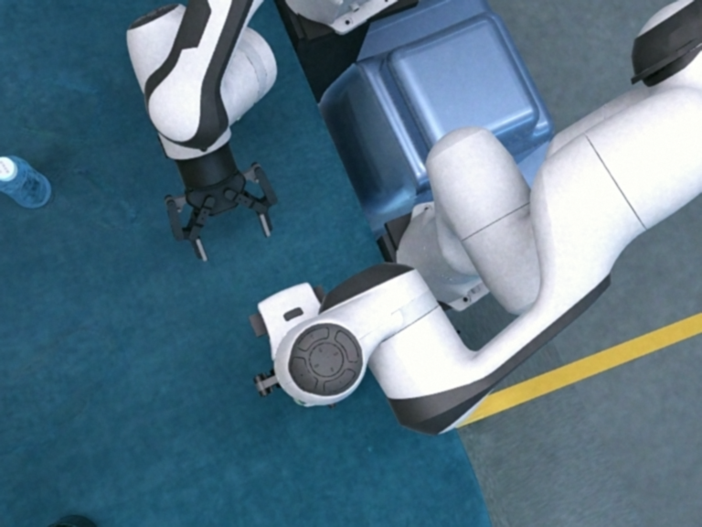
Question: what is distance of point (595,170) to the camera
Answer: Looking through the camera, point (595,170) is about 0.80 m away.

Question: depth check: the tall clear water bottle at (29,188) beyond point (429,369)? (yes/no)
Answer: Yes

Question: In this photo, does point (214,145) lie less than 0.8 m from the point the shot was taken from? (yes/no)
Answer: No

